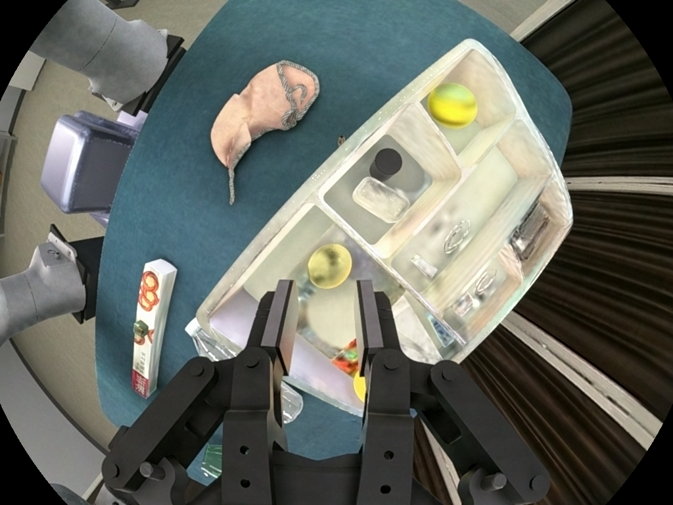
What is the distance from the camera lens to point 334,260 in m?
0.12

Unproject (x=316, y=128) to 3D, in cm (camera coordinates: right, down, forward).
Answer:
(-2.8, -17.1, 32.1)

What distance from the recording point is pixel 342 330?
151 millimetres

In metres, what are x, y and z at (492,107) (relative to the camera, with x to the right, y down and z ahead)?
(0.098, -0.091, 0.120)

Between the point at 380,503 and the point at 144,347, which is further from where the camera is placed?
the point at 144,347

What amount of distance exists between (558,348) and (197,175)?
30.31 inches

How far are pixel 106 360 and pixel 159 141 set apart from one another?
52.8cm

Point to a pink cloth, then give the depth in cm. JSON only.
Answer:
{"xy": [259, 100], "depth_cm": 28.7}

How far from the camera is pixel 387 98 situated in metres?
0.31

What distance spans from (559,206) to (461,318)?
112mm

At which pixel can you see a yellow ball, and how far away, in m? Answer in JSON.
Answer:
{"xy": [441, 100], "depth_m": 0.123}

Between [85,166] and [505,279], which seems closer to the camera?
[505,279]

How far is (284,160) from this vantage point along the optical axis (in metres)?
0.33

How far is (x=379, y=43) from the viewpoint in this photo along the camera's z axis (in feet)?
0.97

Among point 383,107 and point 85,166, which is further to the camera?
point 85,166

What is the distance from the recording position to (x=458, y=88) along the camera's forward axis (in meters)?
0.12

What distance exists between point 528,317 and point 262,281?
0.67 m

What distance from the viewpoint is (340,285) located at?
0.14 meters

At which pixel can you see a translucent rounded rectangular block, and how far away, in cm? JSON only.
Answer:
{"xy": [396, 209], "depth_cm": 13.6}

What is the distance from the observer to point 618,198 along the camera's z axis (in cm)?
36.6
